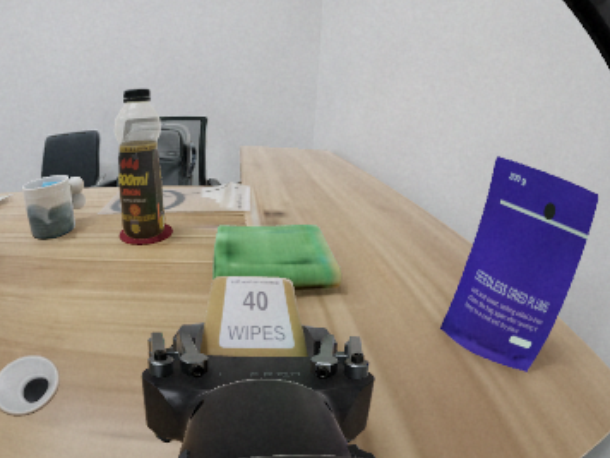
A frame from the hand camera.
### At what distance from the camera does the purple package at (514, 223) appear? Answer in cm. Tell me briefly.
Roughly 27.0 cm from the viewpoint.

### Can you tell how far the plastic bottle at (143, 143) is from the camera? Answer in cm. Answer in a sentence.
I'd say 38.7 cm.

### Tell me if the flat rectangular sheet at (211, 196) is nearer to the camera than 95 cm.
yes

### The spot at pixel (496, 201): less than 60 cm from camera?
yes

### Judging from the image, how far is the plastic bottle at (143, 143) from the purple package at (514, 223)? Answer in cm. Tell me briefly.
About 47.1 cm apart.

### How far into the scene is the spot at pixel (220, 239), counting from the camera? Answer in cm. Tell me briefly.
Somewhere near 41.0 cm.

